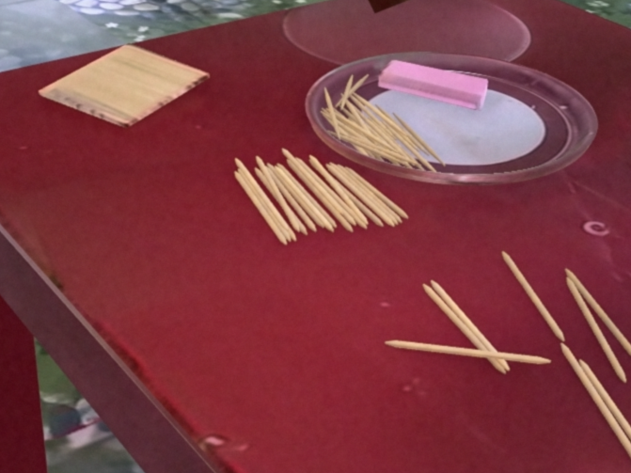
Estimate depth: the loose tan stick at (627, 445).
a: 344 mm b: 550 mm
a

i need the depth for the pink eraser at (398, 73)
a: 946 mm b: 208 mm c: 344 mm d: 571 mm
d

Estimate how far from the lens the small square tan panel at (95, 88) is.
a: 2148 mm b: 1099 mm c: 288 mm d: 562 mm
d

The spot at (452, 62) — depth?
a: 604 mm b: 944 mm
a

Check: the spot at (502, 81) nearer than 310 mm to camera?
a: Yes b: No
b

